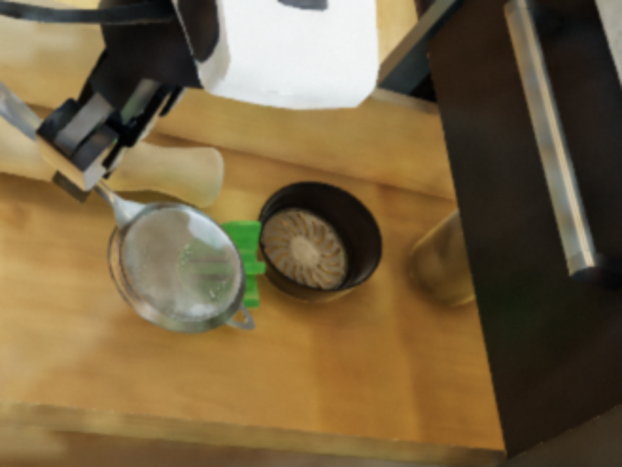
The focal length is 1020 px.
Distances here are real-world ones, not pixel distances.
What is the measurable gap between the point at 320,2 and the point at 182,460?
0.279 metres

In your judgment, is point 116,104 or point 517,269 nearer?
point 116,104

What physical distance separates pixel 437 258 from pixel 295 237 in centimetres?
10.4

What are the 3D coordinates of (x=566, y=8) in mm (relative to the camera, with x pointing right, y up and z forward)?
(144, 127, 582)

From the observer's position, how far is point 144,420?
1.647 ft

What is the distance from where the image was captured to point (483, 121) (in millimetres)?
635

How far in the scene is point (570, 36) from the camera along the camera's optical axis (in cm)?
57.5

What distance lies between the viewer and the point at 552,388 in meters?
0.541

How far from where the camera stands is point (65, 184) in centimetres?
51.7

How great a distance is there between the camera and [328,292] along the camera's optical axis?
682mm

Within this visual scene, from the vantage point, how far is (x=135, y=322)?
0.632 metres

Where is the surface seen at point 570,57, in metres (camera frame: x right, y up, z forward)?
(0.144, 0.098, 0.573)

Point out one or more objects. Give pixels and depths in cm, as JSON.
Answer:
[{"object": "small round strainer", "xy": [197, 299], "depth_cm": 51.6}, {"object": "small round black bowl", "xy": [328, 208], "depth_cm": 73.9}]

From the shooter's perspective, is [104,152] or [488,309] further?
[488,309]

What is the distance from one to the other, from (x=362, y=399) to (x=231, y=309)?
0.608ft

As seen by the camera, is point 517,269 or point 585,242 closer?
point 585,242

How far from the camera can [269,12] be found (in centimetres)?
34.1

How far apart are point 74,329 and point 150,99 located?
206mm
